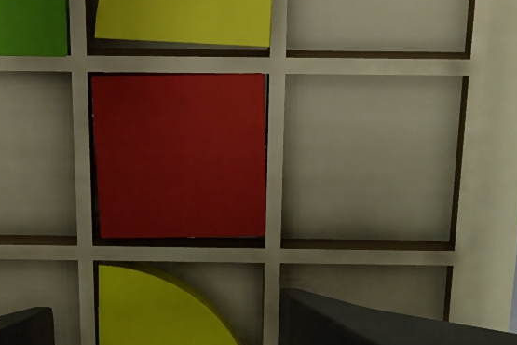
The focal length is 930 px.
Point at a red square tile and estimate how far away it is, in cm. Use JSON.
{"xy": [182, 172], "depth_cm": 13.5}
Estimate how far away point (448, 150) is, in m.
0.14
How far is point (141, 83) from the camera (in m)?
0.13
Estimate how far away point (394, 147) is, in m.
0.14
